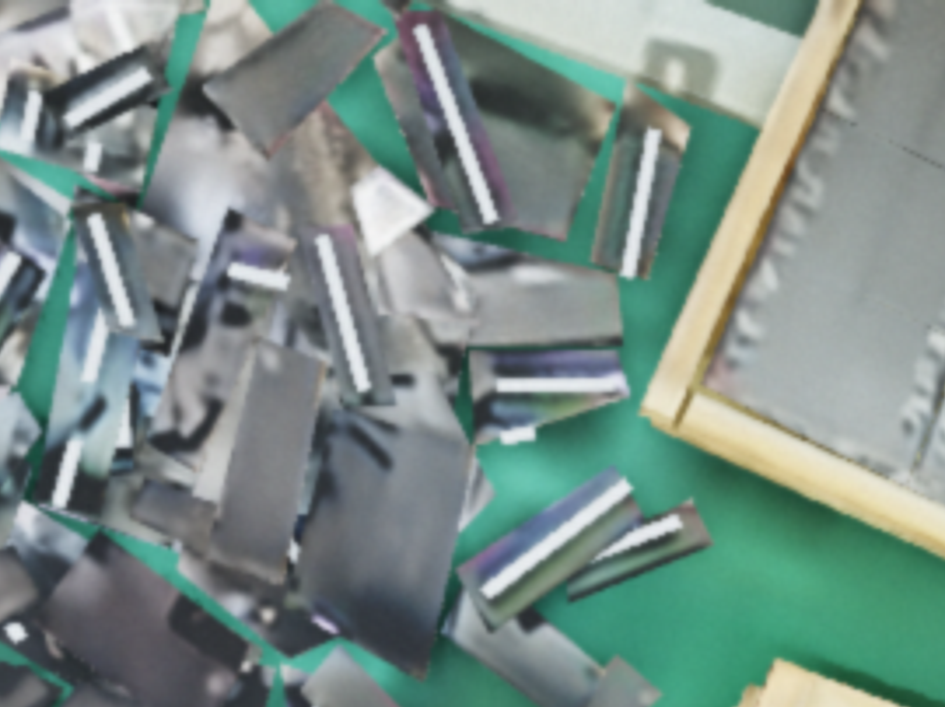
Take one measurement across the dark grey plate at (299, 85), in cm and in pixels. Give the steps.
Physical size ≈ 7.0 cm
Edge pixels: (234, 123), (348, 10)
Apparent size = √((348 - 234)² + (123 - 10)²) = 161 px
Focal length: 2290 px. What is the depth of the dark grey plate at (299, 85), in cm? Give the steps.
Distance from the camera = focal length · physical size / apparent size = 2290 · 7.0 / 161 = 99.6 cm
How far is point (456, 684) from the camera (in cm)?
93.4
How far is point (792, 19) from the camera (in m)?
0.999
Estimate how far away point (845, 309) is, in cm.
96.6
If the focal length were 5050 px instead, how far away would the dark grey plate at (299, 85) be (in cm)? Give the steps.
Distance from the camera = focal length · physical size / apparent size = 5050 · 7.0 / 161 = 219.6 cm
